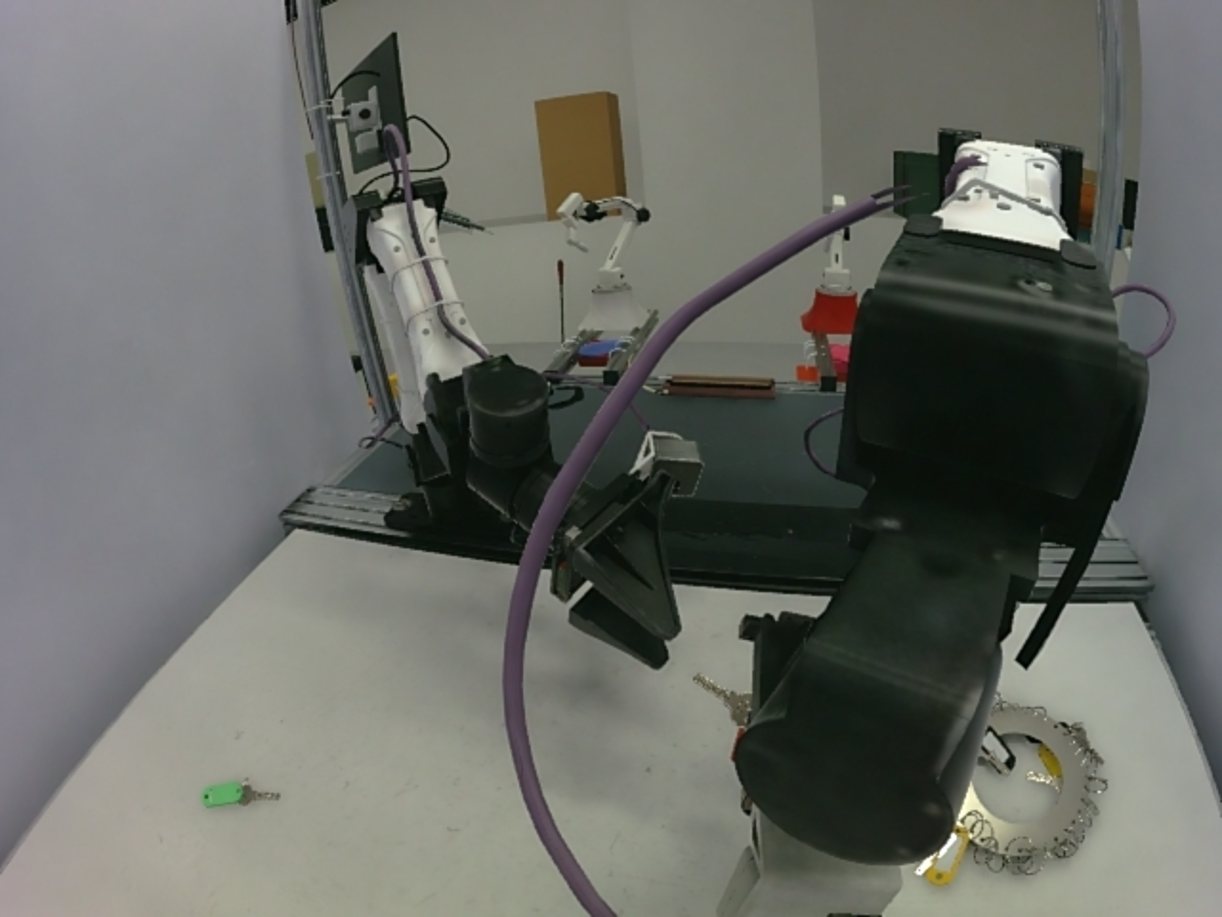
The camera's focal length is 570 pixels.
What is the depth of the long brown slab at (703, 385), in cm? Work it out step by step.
Physical size ≈ 20.3 cm
Opposite edges: (662, 384), (774, 388)
Size in the image = √((774 − 662)² + (388 − 384)²) = 112 px
Distance from the camera = focal length × physical size / size in the image = 570 × 20.3 / 112 = 103.3 cm
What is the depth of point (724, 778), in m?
0.391
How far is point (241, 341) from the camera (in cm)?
69.0
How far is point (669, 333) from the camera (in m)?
0.174
